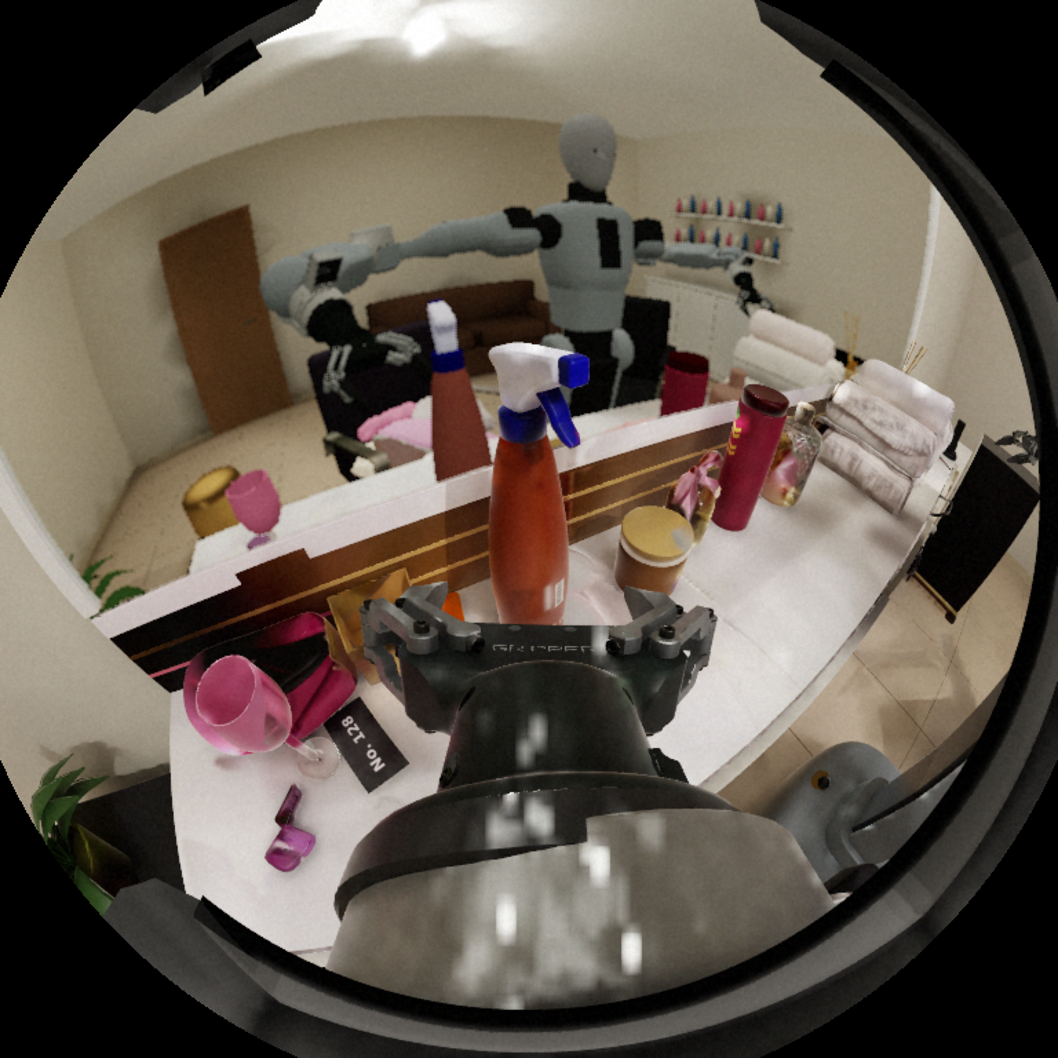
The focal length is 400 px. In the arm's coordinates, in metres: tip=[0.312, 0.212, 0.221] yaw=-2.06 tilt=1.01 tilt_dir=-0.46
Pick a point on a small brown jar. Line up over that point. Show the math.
Small brown jar: at (664, 579)
Where the gripper would land: (537, 692)
Offset right in the image ≈ 0.128 m
Offset up in the image ≈ 0.098 m
Image right, in the arm's axes = (cos(yaw), sin(yaw)) = (cos(-2.06), sin(-2.06)) = (-0.470, -0.883)
Image up, in the arm's axes = (-sin(yaw), cos(yaw)) = (0.883, -0.470)
Move = offset right × image right + offset up × image up = 0.128 × (-0.470, -0.883) + 0.098 × (0.883, -0.470) = (0.026, -0.159) m
Target = tip + move = (0.312, 0.212) + (0.026, -0.159) = (0.338, 0.053) m
Distance to move = √(0.026² + (-0.159)²) = 0.161 m
Lined up to begin with (within 0.02 m)? 0.161 ≥ 0.02, so no
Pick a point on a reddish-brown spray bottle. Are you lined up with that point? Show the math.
Reddish-brown spray bottle: at (542, 520)
Where the gripper would land: (537, 692)
Offset right in the image ≈ 0.005 m
Offset up in the image ≈ 0.051 m
Image right, in the arm's axes = (cos(yaw), sin(yaw)) = (cos(-2.06), sin(-2.06)) = (-0.470, -0.883)
Image up, in the arm's axes = (-sin(yaw), cos(yaw)) = (0.883, -0.470)
Move = offset right × image right + offset up × image up = 0.005 × (-0.470, -0.883) + 0.051 × (0.883, -0.470) = (0.043, -0.028) m
Target = tip + move = (0.312, 0.212) + (0.043, -0.028) = (0.355, 0.184) m
Distance to move = √(0.043² + (-0.028)²) = 0.051 m
Lined up (within 0.02 m)? 0.051 ≥ 0.02, so no
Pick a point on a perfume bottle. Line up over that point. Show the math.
Perfume bottle: at (693, 500)
Where the gripper would land: (537, 692)
Offset right in the image ≈ 0.174 m
Offset up in the image ≈ 0.177 m
Image right, in the arm's axes = (cos(yaw), sin(yaw)) = (cos(-2.06), sin(-2.06)) = (-0.470, -0.883)
Image up, in the arm's axes = (-sin(yaw), cos(yaw)) = (0.883, -0.470)
Move = offset right × image right + offset up × image up = 0.174 × (-0.470, -0.883) + 0.177 × (0.883, -0.470) = (0.075, -0.237) m
Target = tip + move = (0.312, 0.212) + (0.075, -0.237) = (0.387, -0.025) m
Distance to move = √(0.075² + (-0.237)²) = 0.249 m
Lined up to begin with (within 0.02 m)? 0.249 ≥ 0.02, so no
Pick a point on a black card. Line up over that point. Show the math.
Black card: at (379, 755)
Where the gripper would land: (537, 692)
Offset right in the image ≈ -0.137 m
Offset up in the image ≈ -0.072 m
Image right, in the arm's axes = (cos(yaw), sin(yaw)) = (cos(-2.06), sin(-2.06)) = (-0.470, -0.883)
Image up, in the arm's axes = (-sin(yaw), cos(yaw)) = (0.883, -0.470)
Move = offset right × image right + offset up × image up = -0.137 × (-0.470, -0.883) + (-0.072) × (0.883, -0.470) = (0.001, 0.155) m
Target = tip + move = (0.312, 0.212) + (0.001, 0.155) = (0.313, 0.367) m
Distance to move = √(0.001² + 0.155²) = 0.155 m
Lined up to begin with (within 0.02 m)? 0.155 ≥ 0.02, so no
